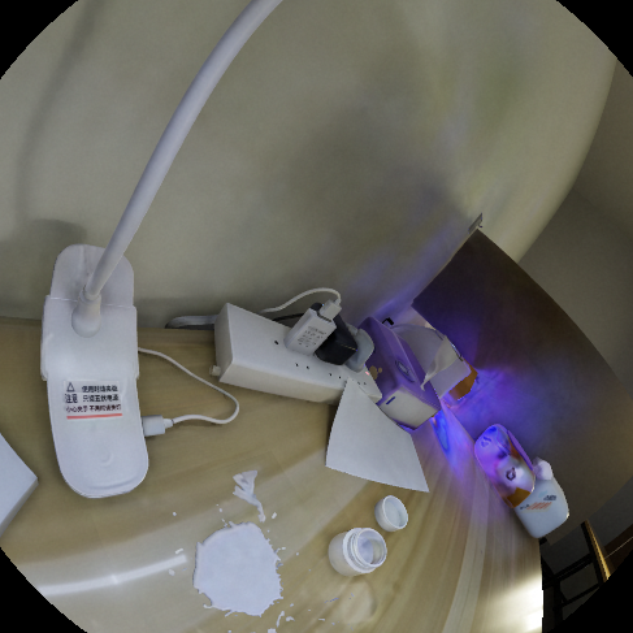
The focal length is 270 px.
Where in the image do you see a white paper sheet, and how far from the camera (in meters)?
(395, 456), 0.266 meters

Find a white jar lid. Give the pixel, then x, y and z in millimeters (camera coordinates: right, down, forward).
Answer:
[395, 514], at (70, 176, 190)

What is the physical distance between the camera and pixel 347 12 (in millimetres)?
94

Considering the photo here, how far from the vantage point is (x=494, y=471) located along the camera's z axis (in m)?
0.362

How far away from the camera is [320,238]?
0.264 meters

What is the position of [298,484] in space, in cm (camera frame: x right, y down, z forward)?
(-1.3, 12.0, 16.8)

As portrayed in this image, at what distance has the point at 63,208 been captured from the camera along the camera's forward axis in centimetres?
9.8

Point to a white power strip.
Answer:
(252, 356)

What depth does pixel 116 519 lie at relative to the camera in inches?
3.03

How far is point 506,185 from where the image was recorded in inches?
18.21

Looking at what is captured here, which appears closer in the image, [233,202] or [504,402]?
[233,202]

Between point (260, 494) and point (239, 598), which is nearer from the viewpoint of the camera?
point (239, 598)

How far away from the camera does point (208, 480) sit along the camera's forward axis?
5.12 inches

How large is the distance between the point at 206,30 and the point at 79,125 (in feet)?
0.265

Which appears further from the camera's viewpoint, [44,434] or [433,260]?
[433,260]

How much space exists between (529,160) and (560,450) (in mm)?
680

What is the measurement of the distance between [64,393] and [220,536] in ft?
0.344

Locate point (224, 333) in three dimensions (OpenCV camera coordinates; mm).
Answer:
(-76, 14, 214)

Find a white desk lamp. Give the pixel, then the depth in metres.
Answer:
(76, 347), 0.087 metres

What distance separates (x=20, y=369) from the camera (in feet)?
0.274

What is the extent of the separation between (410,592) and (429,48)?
1.471ft
